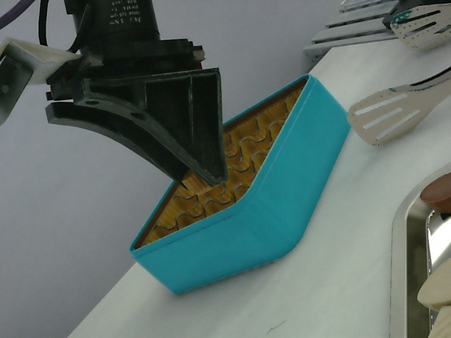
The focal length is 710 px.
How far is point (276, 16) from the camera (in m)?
0.98
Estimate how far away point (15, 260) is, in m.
0.90
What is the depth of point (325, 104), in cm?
64.9
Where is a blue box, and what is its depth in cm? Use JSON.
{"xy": [299, 158], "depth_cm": 60.2}
